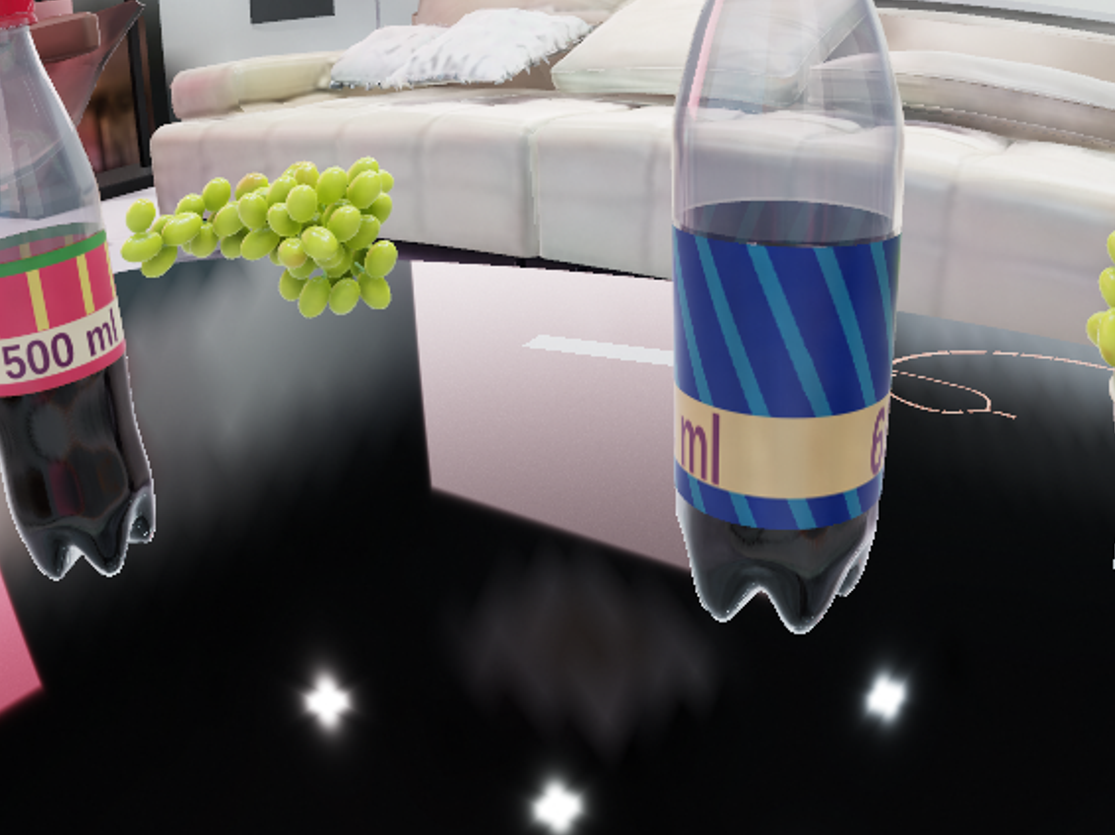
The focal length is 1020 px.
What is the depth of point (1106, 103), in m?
1.56
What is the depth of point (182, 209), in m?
0.63
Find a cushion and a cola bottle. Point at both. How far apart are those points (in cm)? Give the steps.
Cushion: pixel (989, 93), depth ≈ 166.8 cm
Cola bottle: pixel (788, 335), depth ≈ 25.4 cm
Gap in the image plane ≈ 96.8 cm
Depth gap = 166.8 − 25.4 = 141.4 cm
Total distance = √(gap in the image plane² + depth gap²) = √(96.8² + 141.4²) = 171.4 cm
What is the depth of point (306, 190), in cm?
58.3
